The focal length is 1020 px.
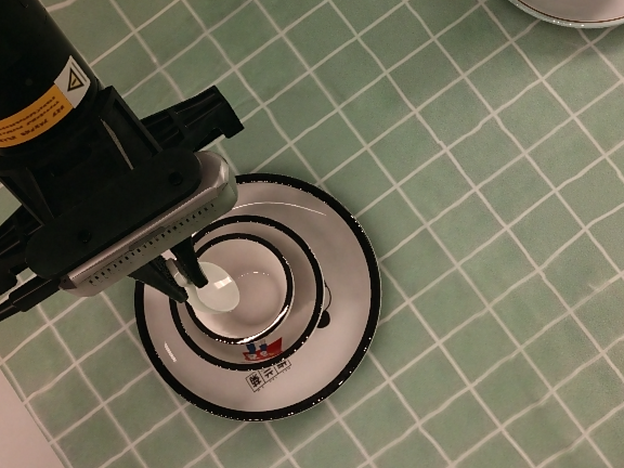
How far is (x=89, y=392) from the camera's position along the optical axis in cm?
79.6

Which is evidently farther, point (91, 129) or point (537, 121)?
point (537, 121)

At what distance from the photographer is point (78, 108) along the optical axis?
44.7 cm

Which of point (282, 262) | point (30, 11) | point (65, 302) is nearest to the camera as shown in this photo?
point (30, 11)

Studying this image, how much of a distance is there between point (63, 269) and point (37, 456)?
42.4cm

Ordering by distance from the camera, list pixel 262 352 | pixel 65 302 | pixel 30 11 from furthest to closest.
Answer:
1. pixel 65 302
2. pixel 262 352
3. pixel 30 11

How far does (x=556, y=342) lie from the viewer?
75.7 centimetres

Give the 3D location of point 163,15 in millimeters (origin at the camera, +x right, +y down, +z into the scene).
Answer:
(-121, -178, 832)

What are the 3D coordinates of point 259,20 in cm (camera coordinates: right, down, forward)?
(-4.2, -17.2, 81.9)

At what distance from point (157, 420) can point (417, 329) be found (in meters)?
0.211

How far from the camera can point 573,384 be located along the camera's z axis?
0.751 meters

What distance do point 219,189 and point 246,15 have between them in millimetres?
427

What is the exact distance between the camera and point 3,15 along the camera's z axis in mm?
410

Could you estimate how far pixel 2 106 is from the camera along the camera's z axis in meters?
0.429

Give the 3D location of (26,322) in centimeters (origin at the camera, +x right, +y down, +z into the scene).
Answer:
(-22.5, 6.9, 81.1)

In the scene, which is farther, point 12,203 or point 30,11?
point 12,203

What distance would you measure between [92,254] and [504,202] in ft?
1.411

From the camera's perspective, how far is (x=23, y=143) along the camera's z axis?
44.4cm

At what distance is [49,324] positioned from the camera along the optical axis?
80.8 centimetres

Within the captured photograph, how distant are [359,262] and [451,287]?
7.3 cm

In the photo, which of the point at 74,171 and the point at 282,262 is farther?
the point at 282,262

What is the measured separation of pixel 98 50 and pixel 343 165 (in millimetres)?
225

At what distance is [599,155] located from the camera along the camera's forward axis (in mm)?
772
